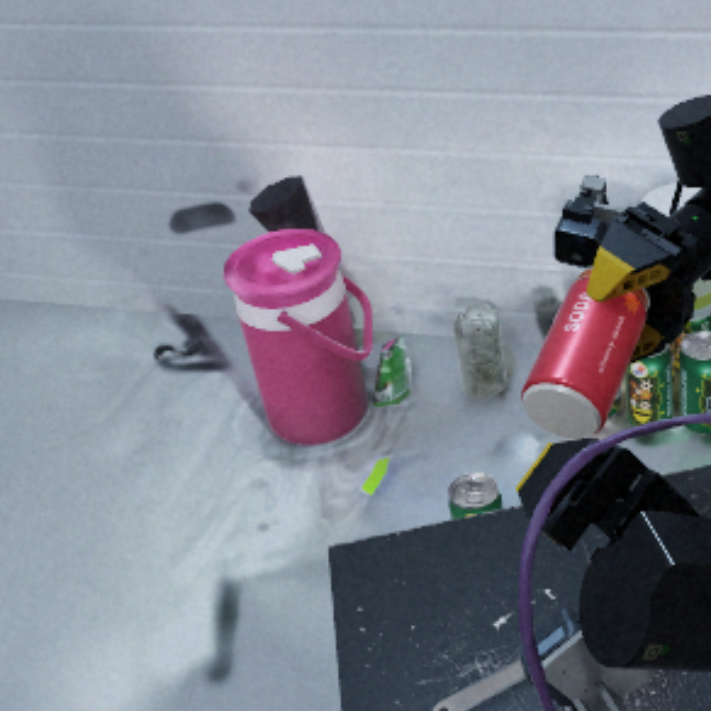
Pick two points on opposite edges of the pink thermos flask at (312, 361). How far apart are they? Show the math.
Physical size: about 14.8 cm
Edge pixels: (256, 375), (372, 348)
Size in pixels = sqrt((372 - 256)^2 + (375 - 348)^2) = 119 px
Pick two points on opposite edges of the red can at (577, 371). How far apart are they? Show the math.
Physical size: about 11.3 cm
Edge pixels: (552, 432), (609, 299)
Size in pixels = sqrt((609 - 552)^2 + (432 - 299)^2) = 145 px
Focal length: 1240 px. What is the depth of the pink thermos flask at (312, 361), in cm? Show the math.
Depth = focal length * physical size / size in pixels = 1240 * 14.8 / 119 = 154.2 cm
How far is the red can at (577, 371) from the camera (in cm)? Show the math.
Depth = focal length * physical size / size in pixels = 1240 * 11.3 / 145 = 96.6 cm
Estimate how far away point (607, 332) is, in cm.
95.3
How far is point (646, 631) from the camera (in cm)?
55.3
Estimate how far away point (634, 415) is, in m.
1.512
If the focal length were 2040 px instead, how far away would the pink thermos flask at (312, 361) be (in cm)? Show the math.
Depth = focal length * physical size / size in pixels = 2040 * 14.8 / 119 = 253.7 cm
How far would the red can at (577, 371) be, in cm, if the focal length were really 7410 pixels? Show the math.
Depth = focal length * physical size / size in pixels = 7410 * 11.3 / 145 = 577.5 cm
